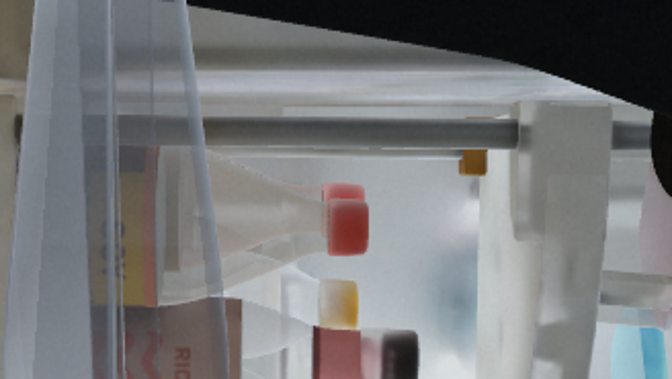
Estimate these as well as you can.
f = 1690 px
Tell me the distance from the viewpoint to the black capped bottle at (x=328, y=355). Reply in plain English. The black capped bottle at (x=328, y=355) sits 925 mm from the camera.
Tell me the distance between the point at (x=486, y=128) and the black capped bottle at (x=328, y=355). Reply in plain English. Going straight from the point at (x=486, y=128) to the black capped bottle at (x=328, y=355) covers 162 mm.
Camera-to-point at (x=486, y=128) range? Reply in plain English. The point at (x=486, y=128) has a depth from the camera of 851 mm.
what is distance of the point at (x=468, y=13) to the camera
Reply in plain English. The camera sees the point at (x=468, y=13) at a depth of 130 mm.
